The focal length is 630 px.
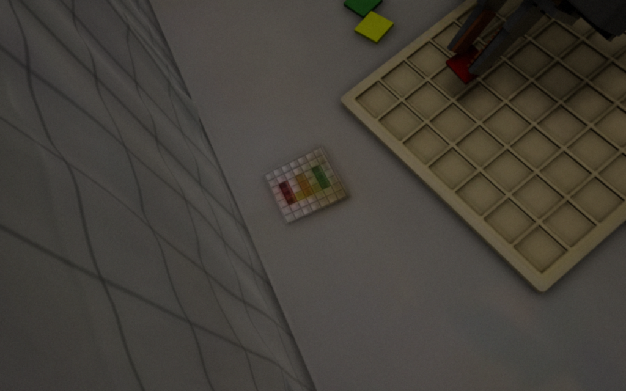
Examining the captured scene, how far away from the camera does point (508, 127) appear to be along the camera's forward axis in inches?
19.14

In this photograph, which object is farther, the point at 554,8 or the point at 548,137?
the point at 548,137

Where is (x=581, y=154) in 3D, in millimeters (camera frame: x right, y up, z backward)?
(199, 30, -467)

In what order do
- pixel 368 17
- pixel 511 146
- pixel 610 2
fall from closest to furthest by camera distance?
pixel 610 2
pixel 511 146
pixel 368 17

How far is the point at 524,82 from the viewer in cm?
50.1

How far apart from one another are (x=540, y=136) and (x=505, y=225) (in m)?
0.08

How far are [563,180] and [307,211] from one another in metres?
0.19

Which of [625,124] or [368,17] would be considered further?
[368,17]

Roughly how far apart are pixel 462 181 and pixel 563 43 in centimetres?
15.0

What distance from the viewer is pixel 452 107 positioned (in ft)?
1.65

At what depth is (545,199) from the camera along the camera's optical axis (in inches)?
18.00

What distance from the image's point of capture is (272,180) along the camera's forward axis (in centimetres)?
50.2

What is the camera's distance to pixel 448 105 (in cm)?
50.0

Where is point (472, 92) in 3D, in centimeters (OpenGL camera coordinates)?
(12.8, 8.3, -50.5)

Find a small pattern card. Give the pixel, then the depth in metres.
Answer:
[304, 192], 0.493 metres

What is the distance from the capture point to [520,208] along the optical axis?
455 mm

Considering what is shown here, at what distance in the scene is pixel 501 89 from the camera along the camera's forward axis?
501 mm

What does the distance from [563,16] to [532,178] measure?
11.7cm

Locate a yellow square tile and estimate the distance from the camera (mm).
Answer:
(372, 32), 545 mm
